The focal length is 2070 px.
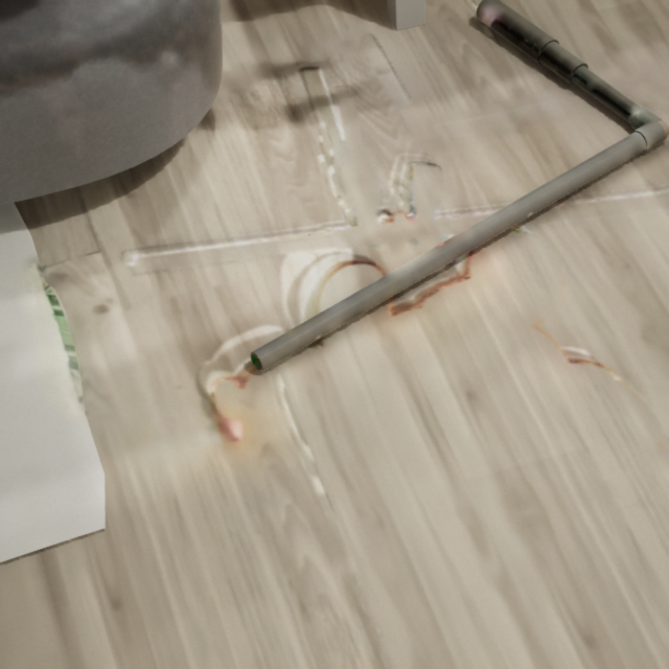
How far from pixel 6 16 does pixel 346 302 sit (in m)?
0.485

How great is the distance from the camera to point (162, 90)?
7.641 feet

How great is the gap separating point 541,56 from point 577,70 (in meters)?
0.054

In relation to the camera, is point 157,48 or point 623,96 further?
point 623,96

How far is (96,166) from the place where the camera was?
2.349 metres

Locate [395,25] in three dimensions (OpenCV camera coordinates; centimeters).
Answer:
(7.8, -39.2, 263.1)

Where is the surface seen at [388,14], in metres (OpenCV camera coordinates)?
(0.069, -0.410, 2.653)

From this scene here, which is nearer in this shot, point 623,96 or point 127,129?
point 127,129

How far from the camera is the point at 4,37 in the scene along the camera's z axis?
2.243 metres

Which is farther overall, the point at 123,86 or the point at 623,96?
the point at 623,96

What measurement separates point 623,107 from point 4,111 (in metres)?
0.741

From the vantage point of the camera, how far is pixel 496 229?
2.341 meters

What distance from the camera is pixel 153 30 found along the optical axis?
2.286 metres

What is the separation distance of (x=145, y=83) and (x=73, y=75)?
8.9 centimetres

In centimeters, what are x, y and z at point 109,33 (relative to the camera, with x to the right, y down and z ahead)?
(-24.6, -32.8, 226.2)

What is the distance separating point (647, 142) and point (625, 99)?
0.074 metres

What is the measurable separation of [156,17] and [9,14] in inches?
6.29

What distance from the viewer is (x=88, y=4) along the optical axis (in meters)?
2.273

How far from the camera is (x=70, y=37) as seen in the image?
2.251 meters

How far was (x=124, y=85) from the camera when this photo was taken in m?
2.287

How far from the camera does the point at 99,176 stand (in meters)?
2.361
